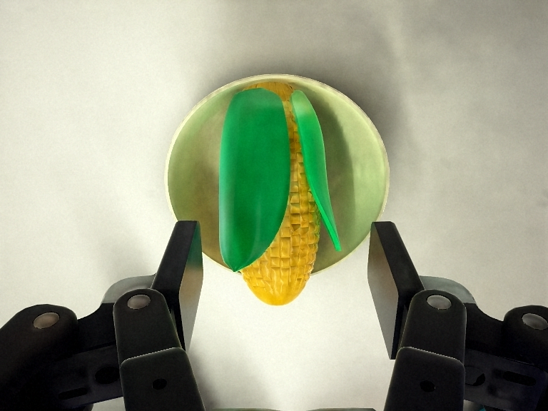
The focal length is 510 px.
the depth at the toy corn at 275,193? Around 171 mm.
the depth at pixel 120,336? Around 102 mm.
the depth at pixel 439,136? Around 215 mm.
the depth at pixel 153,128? Around 214 mm.
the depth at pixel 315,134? Around 183 mm.
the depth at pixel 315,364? Around 273 mm.
